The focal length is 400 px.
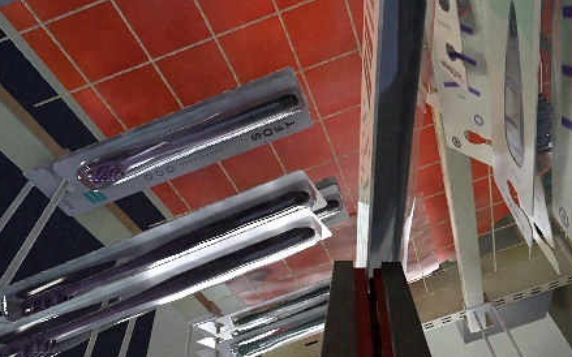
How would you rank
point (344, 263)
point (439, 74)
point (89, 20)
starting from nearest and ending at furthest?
point (344, 263) < point (439, 74) < point (89, 20)

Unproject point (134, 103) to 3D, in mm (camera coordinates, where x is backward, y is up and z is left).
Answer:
(-465, 83, 162)

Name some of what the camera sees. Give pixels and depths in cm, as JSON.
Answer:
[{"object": "toothbrush packet", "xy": [396, 24], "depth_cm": 6.8}]

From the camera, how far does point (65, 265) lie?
239mm

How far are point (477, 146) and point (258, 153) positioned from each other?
303 mm

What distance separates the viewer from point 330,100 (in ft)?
1.573

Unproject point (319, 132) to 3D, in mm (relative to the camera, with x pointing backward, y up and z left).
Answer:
(-507, 59, -47)

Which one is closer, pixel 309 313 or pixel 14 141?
pixel 14 141

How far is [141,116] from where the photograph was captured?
475mm

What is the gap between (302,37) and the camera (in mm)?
428

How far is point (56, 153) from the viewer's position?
0.379m

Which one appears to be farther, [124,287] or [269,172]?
[269,172]

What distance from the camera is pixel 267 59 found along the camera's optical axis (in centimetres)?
44.2

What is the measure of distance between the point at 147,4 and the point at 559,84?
1.244ft

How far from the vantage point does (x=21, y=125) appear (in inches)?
14.00

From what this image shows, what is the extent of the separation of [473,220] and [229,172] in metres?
0.315

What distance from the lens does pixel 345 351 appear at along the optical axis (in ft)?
0.238

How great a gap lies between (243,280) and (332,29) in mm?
415
